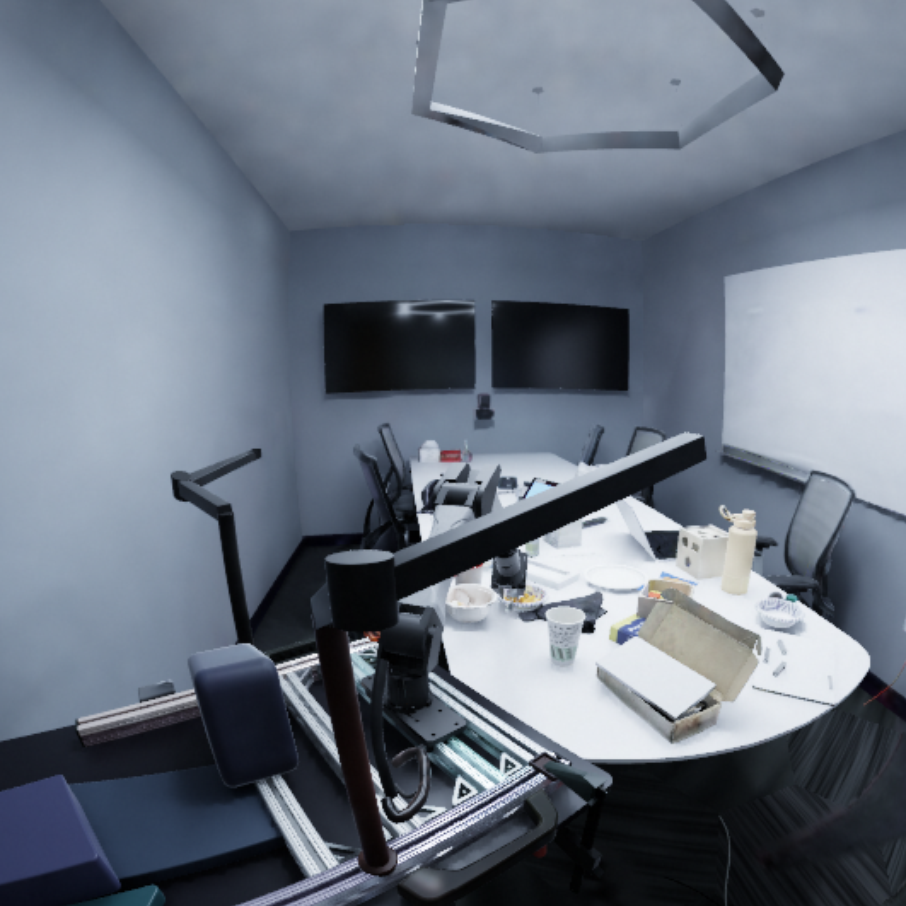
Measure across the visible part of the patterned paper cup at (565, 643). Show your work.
Actual size ≈ 13.7 cm
Edge pixels: (565, 607), (565, 667)
Apparent size = 667 − 607 = 60 px
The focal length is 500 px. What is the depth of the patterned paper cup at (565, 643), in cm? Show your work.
Depth = focal length × actual size / apparent size = 500 × 13.7 / 60 = 114.2 cm
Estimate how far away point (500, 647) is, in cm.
117.6
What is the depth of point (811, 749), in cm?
161.6
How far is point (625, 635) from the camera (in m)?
1.142
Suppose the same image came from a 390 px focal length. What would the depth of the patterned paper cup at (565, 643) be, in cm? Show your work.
Depth = focal length × actual size / apparent size = 390 × 13.7 / 60 = 89.0 cm
